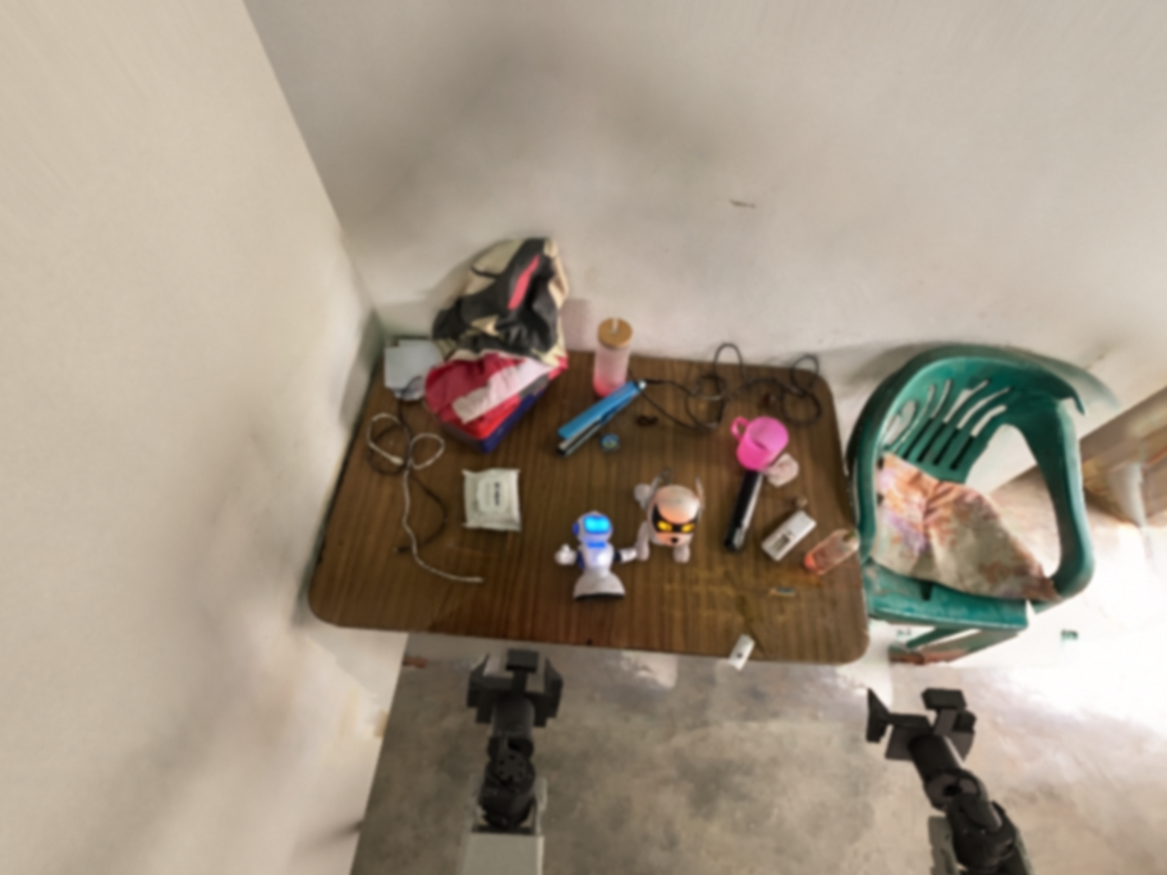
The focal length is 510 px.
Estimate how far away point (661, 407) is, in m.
1.208
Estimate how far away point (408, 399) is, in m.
1.169
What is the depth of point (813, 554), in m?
1.007
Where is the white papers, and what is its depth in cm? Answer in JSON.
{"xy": [407, 370], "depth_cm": 118.5}
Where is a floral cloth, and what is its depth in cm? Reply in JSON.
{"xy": [973, 553], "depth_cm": 126.5}
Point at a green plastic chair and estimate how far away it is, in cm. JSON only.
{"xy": [927, 449], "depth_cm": 133.5}
